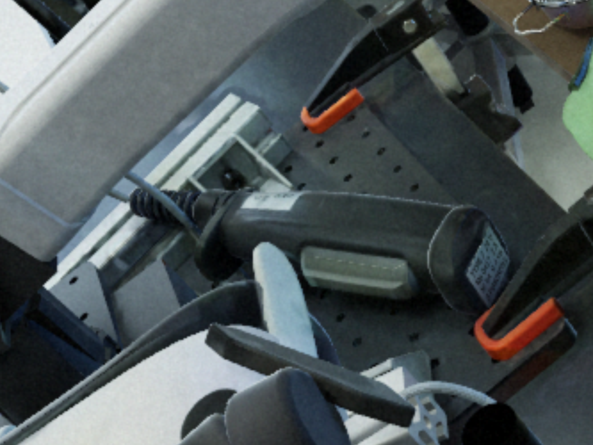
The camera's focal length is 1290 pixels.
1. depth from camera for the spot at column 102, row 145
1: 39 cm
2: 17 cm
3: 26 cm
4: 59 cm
4
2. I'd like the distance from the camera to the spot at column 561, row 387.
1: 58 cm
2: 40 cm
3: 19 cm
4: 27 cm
1
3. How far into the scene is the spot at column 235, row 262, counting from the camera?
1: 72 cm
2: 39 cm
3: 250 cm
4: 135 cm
1
